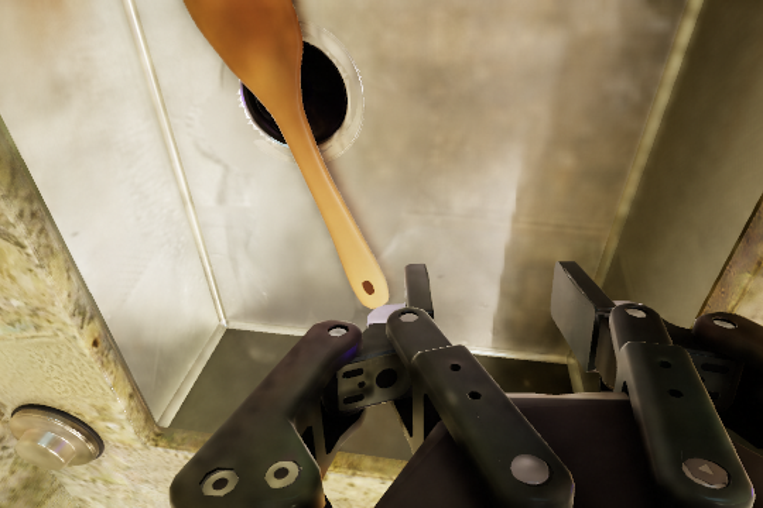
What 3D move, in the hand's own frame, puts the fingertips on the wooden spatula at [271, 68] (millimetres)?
128 mm to the left; 77 mm up; 217 mm forward
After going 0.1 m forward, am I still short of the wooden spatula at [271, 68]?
yep
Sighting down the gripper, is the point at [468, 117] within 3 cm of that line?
nope
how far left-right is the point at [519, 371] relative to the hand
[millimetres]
93 mm to the right
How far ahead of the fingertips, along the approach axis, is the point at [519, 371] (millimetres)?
approx. 242 mm
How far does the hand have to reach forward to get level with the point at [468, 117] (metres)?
approx. 0.214 m
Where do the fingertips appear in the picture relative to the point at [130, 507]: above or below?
above
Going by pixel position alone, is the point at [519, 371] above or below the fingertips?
below
